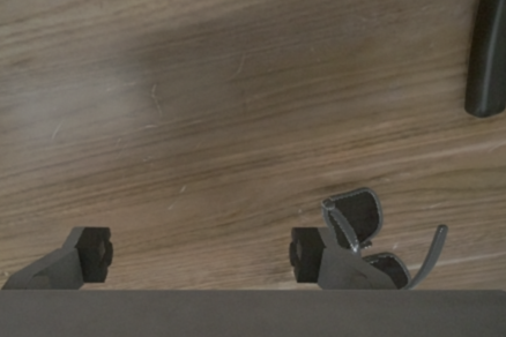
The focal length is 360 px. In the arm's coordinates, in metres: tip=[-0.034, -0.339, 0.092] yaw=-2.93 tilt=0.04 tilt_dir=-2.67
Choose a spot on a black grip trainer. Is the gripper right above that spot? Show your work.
Black grip trainer: at (489, 34)
Spot straight below the gripper: (196, 147)
Gap right in the image ≈ 0.174 m
Gap up in the image ≈ 0.076 m
Image right, in the arm's axes = (cos(yaw), sin(yaw)) = (cos(-2.93), sin(-2.93)) = (-0.978, -0.210)
Image up, in the arm's axes = (-sin(yaw), cos(yaw)) = (0.210, -0.978)
Move = gap right × image right + gap up × image up = 0.174 × (-0.978, -0.210) + 0.076 × (0.210, -0.978) = (-0.154, -0.111) m
New position = tip + move = (-0.034, -0.339) + (-0.154, -0.111) = (-0.188, -0.450) m
Distance to move = √((-0.154)² + (-0.111)²) = 0.190 m
Lined up (within 0.02 m)? 0.190 ≥ 0.02, so no
